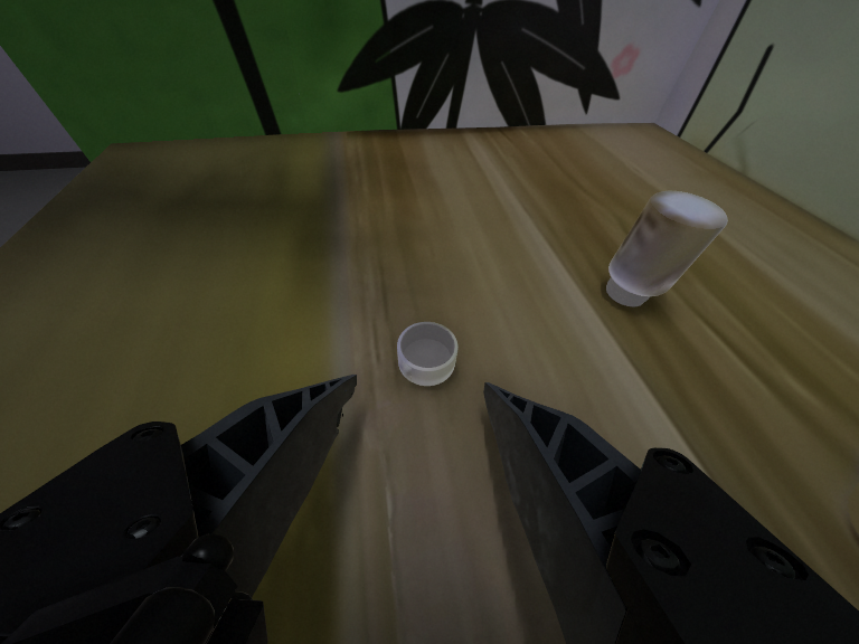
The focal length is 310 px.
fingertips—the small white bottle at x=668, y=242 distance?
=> Approximately 13.0 centimeters.
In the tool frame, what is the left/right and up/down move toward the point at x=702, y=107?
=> Move 28.9 centimeters right and 18.2 centimeters up to align with the point at x=702, y=107.
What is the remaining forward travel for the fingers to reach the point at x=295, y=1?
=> It's 19.8 centimeters.
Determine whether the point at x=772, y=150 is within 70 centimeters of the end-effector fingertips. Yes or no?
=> yes
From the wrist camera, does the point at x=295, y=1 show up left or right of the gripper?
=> It's left for the point at x=295, y=1.
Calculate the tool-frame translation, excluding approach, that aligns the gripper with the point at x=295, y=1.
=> The sideways and vertical offset from the gripper's axis to the point at x=295, y=1 is 10.7 centimeters left and 23.1 centimeters up.
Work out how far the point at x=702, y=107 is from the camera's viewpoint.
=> Depth: 32.8 centimeters.
